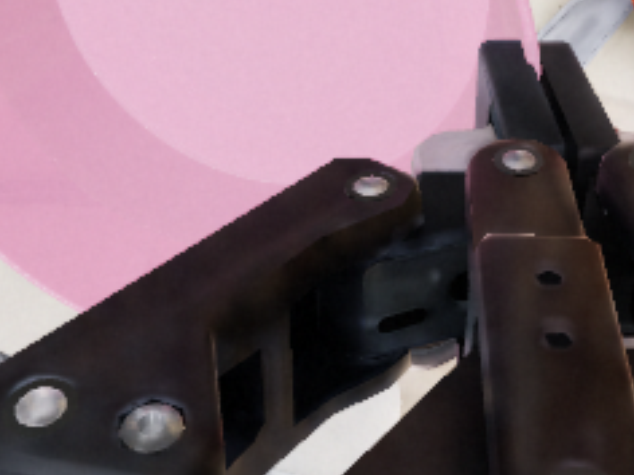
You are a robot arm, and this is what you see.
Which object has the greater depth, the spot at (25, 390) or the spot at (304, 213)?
the spot at (304, 213)

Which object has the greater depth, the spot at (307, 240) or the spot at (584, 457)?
the spot at (307, 240)

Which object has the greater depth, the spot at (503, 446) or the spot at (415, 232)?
the spot at (415, 232)

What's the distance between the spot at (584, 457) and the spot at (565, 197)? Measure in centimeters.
4.5 cm

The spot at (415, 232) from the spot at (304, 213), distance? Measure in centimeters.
1.4 cm

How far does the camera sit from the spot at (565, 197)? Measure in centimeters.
11.8 cm

